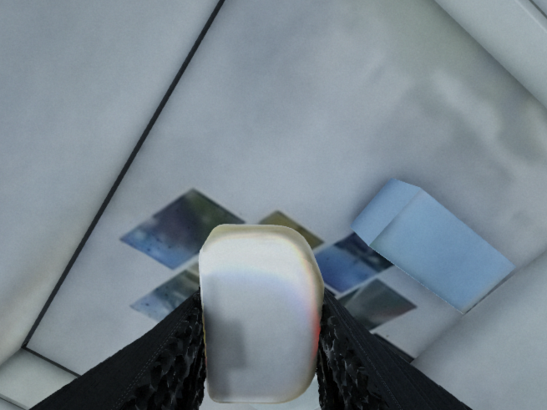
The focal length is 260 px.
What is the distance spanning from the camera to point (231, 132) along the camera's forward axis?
12.5 cm

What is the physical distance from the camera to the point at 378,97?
0.124m

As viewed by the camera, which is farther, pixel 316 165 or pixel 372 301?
pixel 372 301

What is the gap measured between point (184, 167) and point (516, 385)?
0.628ft

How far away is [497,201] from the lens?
14.1 centimetres

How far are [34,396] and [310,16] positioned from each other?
0.796 feet

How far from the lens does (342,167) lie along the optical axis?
0.134 meters

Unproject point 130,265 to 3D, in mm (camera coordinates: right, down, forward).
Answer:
(-80, 34, 141)

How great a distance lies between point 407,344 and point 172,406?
0.157 m

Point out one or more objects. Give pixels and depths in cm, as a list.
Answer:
- white rounded case (265, 269): 7.1 cm
- light blue small box (473, 270): 12.5 cm

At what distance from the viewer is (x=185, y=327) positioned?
0.208 ft

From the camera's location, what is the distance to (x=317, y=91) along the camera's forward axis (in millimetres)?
123

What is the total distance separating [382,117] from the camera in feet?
0.418

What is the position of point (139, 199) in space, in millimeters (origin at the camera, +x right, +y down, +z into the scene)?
(-70, -2, 131)

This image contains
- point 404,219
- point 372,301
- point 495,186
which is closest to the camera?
point 404,219

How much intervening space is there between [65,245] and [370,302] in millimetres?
170

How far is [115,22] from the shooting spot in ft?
0.225

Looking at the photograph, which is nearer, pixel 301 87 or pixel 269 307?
pixel 269 307
